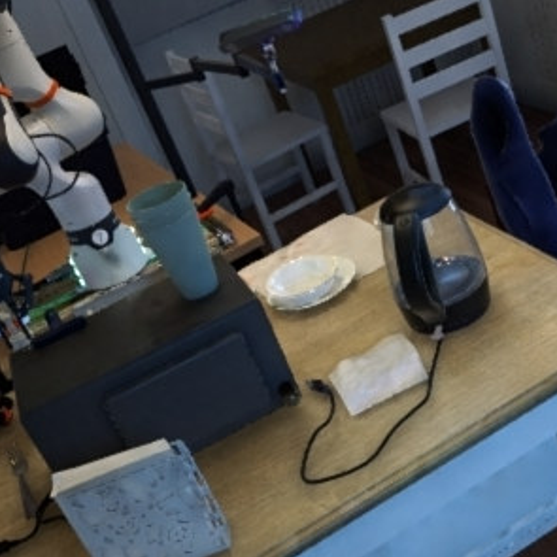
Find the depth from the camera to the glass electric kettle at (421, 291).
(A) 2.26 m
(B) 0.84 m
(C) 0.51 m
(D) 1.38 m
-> (D) 1.38 m
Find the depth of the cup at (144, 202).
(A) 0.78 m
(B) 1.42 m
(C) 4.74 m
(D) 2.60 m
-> (B) 1.42 m
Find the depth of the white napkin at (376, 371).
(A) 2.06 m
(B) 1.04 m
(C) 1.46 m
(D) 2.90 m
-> (C) 1.46 m
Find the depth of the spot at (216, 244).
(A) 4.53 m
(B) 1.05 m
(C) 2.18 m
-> (C) 2.18 m
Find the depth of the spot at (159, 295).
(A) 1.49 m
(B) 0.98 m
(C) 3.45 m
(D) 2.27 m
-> (A) 1.49 m
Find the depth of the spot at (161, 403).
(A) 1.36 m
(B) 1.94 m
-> (A) 1.36 m
